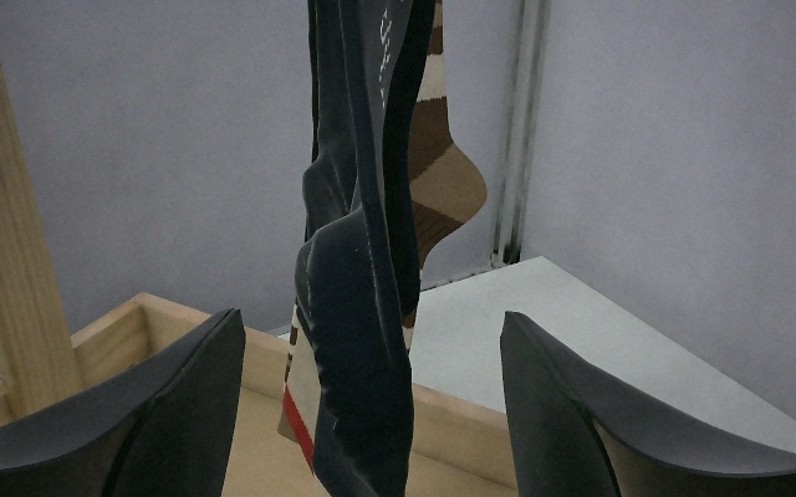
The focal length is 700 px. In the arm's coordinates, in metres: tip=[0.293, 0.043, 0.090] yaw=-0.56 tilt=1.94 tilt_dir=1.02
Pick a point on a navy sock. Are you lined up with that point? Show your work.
Navy sock: pixel (332, 275)
Where the gripper would land, going straight down: (372, 336)
Offset right in the picture ≈ -0.010 m
Offset up in the picture ≈ 0.016 m
Picture right, in the arm's axes = (cos(yaw), sin(yaw)) = (cos(-0.56), sin(-0.56)) = (0.847, -0.531)
Picture up, in the arm's axes = (-sin(yaw), cos(yaw)) = (0.531, 0.847)
Move = offset right * picture right + offset up * picture up = -0.010 * (0.847, -0.531) + 0.016 * (0.531, 0.847) = (0.000, 0.019) m
Goal = tip + move = (0.293, 0.043) + (0.000, 0.019) = (0.293, 0.062) m
Length of the move = sqrt(0.000^2 + 0.019^2) = 0.019 m
Lined up (within 0.02 m)? 0.019 < 0.02, so yes
